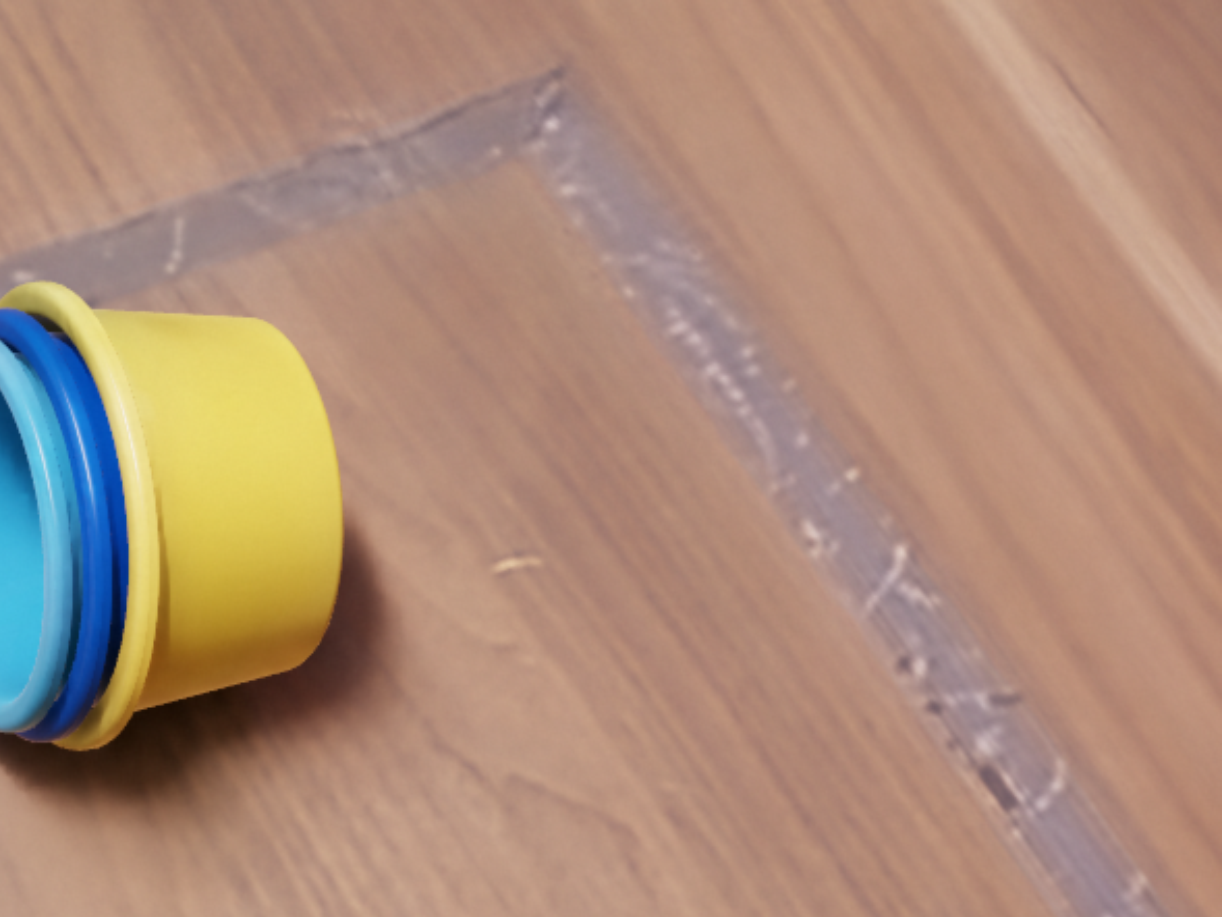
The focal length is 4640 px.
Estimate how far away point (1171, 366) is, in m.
0.966
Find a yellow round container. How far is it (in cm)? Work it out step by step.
Pixel: (223, 532)
Opposite edges: (156, 313), (208, 690)
Apparent size = sqrt((208 - 156)^2 + (690 - 313)^2) = 381 px
Actual size: about 7.1 cm
Depth = focal length * actual size / apparent size = 4640 * 7.1 / 381 = 86.5 cm
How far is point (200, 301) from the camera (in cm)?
95.1
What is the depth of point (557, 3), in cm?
100.5
